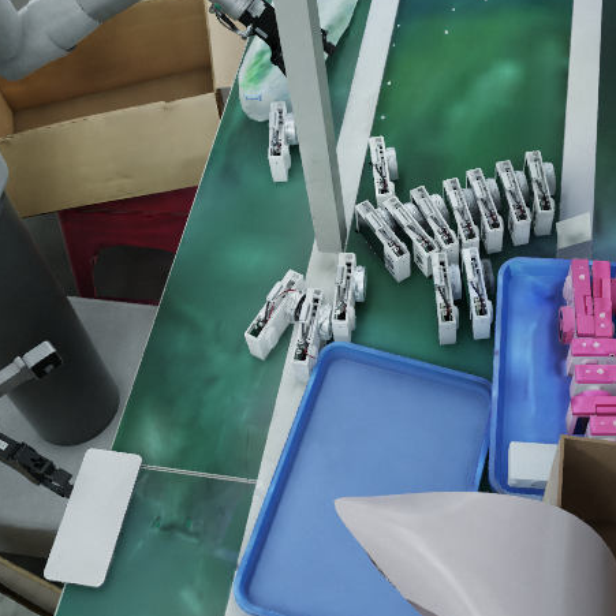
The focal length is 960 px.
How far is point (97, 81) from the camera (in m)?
2.013
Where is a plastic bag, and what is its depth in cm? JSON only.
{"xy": [529, 585], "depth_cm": 89.2}
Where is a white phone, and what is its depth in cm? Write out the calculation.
Pixel: (74, 548)
Edges: (71, 584), (116, 452)
Apparent span = √((116 − 71)² + (584 − 452)²) = 139 px
True span ≈ 16.8 cm
Depth = focal length × true span ÷ apparent span = 960 × 16.8 ÷ 139 = 116.0 cm
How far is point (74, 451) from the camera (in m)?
1.771
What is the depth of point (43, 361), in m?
1.305
